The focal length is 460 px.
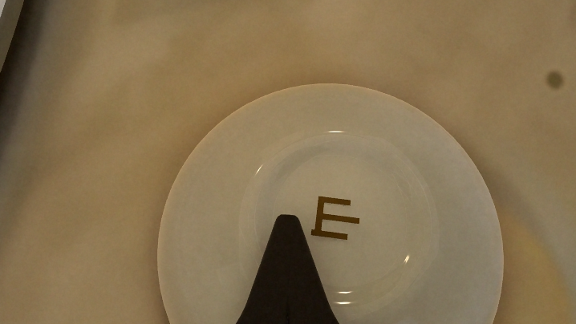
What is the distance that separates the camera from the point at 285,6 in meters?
0.201

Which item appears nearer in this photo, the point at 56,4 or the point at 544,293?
the point at 544,293

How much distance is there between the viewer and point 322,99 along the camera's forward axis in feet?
0.469

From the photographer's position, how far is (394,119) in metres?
0.139

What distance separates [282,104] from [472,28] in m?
0.104

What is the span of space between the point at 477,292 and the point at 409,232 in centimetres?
2.5

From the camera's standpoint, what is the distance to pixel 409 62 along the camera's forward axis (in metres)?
0.192

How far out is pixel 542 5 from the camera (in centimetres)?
20.1

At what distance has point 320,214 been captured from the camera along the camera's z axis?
12.6cm

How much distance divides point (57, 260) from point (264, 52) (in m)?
0.112

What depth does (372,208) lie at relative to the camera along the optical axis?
12.7cm

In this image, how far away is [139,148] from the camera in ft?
0.585

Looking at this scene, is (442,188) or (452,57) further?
(452,57)

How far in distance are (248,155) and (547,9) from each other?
15.6 cm

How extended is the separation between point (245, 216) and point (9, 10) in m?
0.123

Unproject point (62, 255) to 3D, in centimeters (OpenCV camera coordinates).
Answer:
(-8.0, 3.3, 16.5)

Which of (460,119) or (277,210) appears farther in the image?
(460,119)

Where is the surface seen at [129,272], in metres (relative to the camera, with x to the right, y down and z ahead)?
(-0.056, 0.039, 0.163)

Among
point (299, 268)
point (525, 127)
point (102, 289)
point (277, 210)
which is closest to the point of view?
point (299, 268)

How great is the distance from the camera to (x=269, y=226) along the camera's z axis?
125 mm

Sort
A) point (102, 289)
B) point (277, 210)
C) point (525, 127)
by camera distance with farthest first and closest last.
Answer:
point (525, 127), point (102, 289), point (277, 210)

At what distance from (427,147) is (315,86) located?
42 mm

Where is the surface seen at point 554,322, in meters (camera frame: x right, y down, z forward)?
(0.091, 0.055, 0.158)
